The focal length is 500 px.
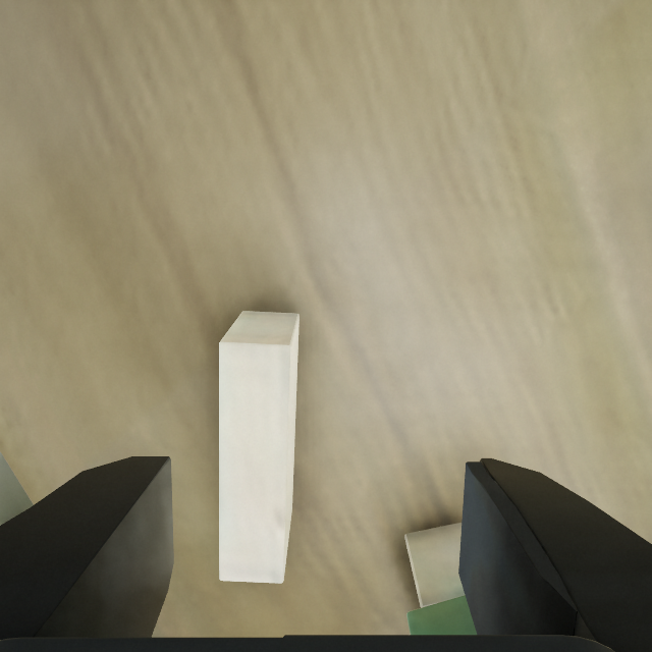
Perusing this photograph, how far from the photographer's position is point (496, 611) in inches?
2.69

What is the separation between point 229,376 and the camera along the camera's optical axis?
105mm

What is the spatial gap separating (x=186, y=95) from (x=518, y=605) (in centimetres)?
12.1

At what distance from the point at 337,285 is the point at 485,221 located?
41mm

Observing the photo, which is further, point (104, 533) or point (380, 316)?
point (380, 316)

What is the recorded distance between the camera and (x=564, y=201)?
0.125 metres

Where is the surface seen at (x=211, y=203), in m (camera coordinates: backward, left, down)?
(-0.125, 0.029, -0.031)

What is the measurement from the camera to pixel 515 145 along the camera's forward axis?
122 mm

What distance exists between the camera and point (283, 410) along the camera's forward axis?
0.349 ft

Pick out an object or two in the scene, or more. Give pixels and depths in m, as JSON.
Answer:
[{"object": "white rectangular block", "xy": [263, 432], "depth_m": 0.108}]

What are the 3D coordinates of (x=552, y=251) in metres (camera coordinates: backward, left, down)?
(-0.128, -0.058, -0.019)

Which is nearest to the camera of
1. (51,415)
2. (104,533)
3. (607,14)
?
(104,533)

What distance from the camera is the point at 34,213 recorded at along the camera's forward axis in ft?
0.414

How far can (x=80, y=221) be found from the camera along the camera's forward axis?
12.7 cm

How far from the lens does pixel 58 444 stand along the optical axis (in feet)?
0.464

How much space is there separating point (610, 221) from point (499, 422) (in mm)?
59

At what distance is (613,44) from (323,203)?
7.6 centimetres

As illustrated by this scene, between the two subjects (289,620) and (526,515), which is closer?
(526,515)
